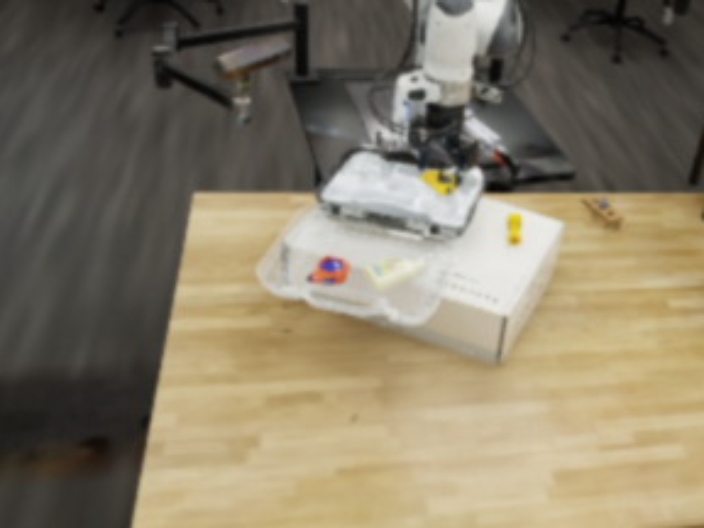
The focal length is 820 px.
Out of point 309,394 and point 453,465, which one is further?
point 309,394

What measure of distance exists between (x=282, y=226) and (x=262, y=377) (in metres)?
0.428

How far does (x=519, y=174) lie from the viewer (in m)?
1.913

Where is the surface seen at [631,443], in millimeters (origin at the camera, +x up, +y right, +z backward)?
(-286, 437, -1251)

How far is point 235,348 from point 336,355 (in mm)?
162

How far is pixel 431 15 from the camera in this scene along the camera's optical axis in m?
1.377

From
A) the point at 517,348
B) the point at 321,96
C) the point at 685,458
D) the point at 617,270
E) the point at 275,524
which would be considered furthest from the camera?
the point at 321,96

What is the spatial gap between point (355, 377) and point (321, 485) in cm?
21.8

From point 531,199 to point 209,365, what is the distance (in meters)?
0.819

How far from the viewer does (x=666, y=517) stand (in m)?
1.140

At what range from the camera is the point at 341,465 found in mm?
1227

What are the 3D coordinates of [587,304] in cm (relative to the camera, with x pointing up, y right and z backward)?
(-7.8, 44.6, -152.8)

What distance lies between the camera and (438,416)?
1.301m

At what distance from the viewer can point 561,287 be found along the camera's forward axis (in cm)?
156.9

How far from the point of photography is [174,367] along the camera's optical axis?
1.389 m

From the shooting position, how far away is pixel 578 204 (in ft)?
5.959

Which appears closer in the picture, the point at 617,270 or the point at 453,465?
the point at 453,465
